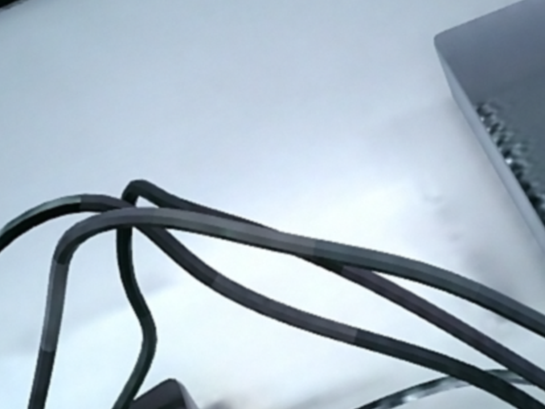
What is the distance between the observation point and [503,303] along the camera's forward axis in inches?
12.13

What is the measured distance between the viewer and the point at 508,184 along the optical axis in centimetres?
45.5

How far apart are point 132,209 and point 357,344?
0.066 meters

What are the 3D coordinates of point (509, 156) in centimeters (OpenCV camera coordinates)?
(7.4, -1.5, 44.0)

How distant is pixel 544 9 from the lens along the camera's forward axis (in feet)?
1.596

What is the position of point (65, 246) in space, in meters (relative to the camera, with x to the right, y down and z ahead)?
(-0.048, 0.010, 0.334)

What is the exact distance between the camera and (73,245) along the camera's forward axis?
0.333 m

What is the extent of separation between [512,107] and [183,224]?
6.88 inches

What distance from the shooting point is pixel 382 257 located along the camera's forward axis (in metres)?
0.308

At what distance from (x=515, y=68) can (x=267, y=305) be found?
0.165 metres

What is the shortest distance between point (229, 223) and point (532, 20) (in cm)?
20.9

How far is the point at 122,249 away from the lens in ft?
1.232

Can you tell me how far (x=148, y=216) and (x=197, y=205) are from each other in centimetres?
2.6

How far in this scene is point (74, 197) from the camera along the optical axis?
342 mm

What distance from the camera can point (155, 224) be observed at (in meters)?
0.318

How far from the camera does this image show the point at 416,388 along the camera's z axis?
39.4cm

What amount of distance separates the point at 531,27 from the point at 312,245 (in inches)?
7.98

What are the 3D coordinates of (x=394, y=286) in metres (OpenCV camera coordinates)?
(0.029, 0.019, 0.332)
